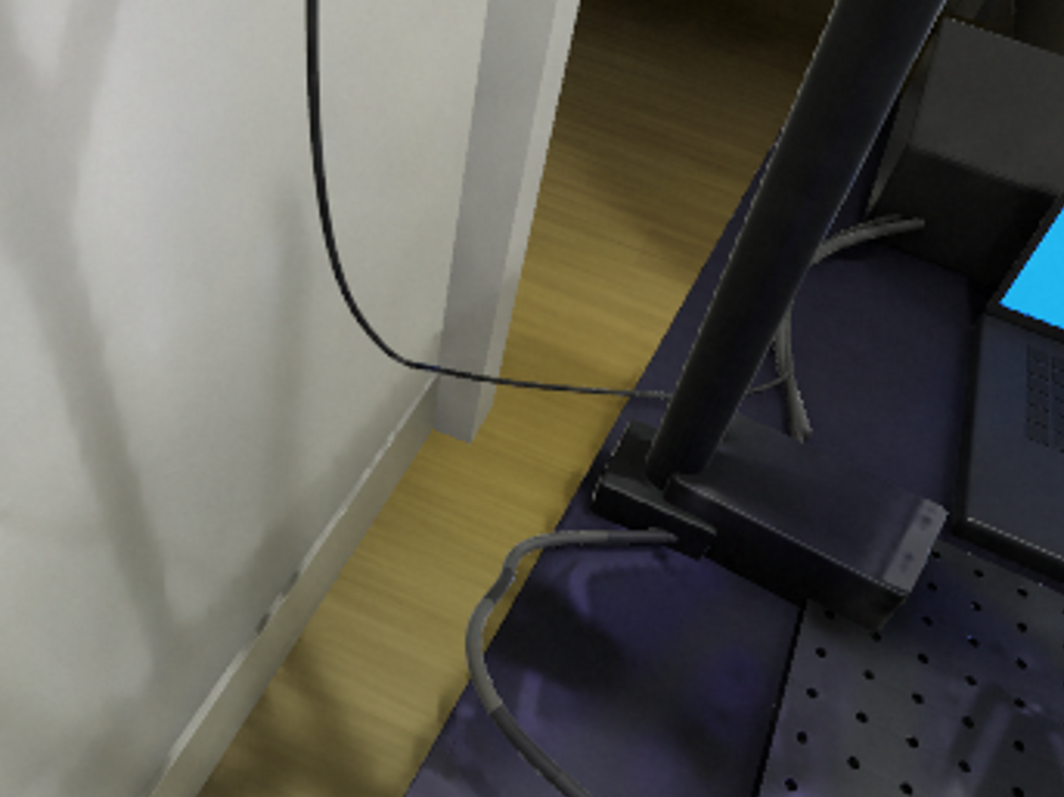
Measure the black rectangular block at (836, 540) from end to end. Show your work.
True size ≈ 12.4 cm
Edges: (693, 474), (917, 578)
Apparent size = sqrt((917 - 693)^2 + (578 - 474)^2) = 247 px
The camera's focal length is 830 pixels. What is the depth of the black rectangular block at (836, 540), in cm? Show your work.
Depth = focal length * true size / apparent size = 830 * 12.4 / 247 = 41.7 cm
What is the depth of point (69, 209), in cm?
48.8
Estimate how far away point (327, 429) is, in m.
1.048
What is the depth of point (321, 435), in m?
1.036
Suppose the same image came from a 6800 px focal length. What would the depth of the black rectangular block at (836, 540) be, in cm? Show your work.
Depth = focal length * true size / apparent size = 6800 * 12.4 / 247 = 341.4 cm
